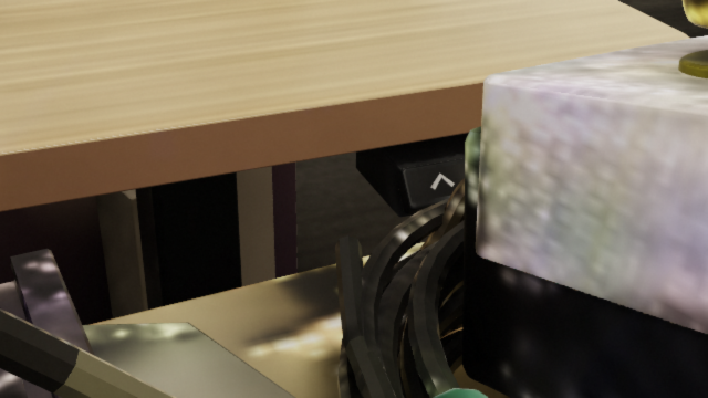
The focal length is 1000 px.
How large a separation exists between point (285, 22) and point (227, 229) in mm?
311

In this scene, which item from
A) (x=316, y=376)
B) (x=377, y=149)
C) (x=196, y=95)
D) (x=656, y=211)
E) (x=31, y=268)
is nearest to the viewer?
(x=656, y=211)

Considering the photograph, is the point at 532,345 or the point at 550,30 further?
the point at 550,30

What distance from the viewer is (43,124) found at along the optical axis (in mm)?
333

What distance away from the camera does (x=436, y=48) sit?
401mm

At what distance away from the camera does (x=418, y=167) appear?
14.86 inches

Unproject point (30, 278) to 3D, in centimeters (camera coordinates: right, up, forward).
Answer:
(-6.8, -1.7, 21.0)

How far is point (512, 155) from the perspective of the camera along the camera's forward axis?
17.1 centimetres

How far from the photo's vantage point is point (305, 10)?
44.1cm

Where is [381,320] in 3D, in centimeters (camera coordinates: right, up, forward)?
(0.6, -2.5, 20.9)

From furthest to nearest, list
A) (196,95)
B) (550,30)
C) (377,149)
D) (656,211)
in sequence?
(550,30)
(377,149)
(196,95)
(656,211)

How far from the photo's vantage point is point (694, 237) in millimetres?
145

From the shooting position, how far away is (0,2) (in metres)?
0.445

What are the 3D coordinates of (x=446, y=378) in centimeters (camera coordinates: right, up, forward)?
(1.7, -3.3, 18.2)

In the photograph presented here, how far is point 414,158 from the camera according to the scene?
38.5cm

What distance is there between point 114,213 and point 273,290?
915 millimetres

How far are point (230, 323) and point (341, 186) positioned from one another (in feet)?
5.747

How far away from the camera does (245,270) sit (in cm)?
127.6

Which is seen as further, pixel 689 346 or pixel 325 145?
pixel 325 145

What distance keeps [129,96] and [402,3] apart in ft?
0.488

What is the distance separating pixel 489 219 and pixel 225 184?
53.2cm

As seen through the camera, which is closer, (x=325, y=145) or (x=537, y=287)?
(x=537, y=287)

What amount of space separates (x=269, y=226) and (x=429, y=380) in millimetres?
1101
